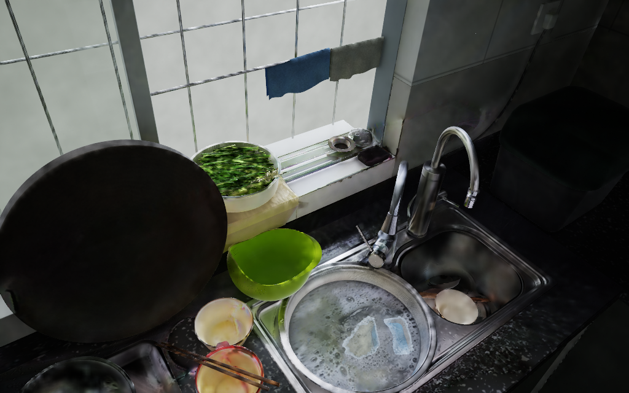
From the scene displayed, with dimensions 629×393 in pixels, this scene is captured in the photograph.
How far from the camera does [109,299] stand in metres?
0.909

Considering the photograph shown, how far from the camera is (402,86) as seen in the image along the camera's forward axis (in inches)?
46.45

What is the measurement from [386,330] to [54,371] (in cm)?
67.5

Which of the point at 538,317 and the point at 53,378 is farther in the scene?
the point at 538,317

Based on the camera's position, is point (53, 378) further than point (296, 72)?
No

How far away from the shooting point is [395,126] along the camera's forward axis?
49.24 inches

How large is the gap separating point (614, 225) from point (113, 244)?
4.381 feet

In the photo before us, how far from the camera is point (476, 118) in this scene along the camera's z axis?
4.697ft

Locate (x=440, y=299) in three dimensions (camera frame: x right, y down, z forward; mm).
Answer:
(347, 285, 1286)

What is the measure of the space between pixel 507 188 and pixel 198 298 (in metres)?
0.913

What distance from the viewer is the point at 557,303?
44.30 inches

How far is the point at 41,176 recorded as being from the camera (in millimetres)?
752

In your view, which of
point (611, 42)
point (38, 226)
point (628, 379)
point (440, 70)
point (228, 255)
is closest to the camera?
point (38, 226)

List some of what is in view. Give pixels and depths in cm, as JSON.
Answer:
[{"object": "dark container", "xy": [562, 121], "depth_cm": 118.7}, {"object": "dark brown sponge", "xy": [369, 159], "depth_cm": 124.5}, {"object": "large round dark disc", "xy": [80, 236], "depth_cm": 82.6}, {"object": "blue rag", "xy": [308, 72], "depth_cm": 108.1}, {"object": "green plastic bowl", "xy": [293, 253], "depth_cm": 115.2}]

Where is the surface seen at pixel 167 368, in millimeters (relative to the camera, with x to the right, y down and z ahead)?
(-288, 338, 916)

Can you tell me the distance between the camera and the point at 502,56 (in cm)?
131.9

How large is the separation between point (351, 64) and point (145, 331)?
2.539 feet

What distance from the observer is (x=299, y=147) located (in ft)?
4.304
